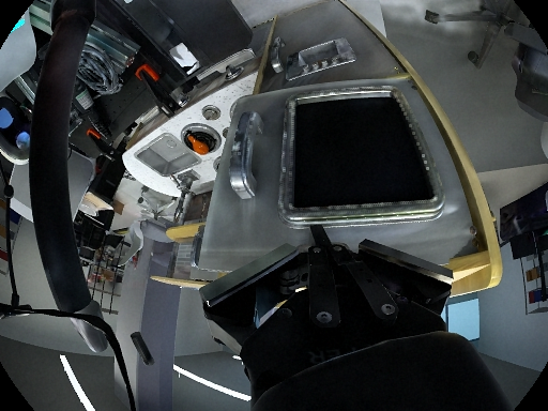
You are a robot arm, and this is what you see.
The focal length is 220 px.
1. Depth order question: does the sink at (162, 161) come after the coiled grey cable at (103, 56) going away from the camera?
Yes.
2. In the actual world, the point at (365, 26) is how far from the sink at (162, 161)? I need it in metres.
0.867
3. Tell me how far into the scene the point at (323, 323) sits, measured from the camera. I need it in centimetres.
6.4
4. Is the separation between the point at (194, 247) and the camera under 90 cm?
Yes.
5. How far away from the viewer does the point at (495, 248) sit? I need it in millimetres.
109
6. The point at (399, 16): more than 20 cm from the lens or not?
Yes.
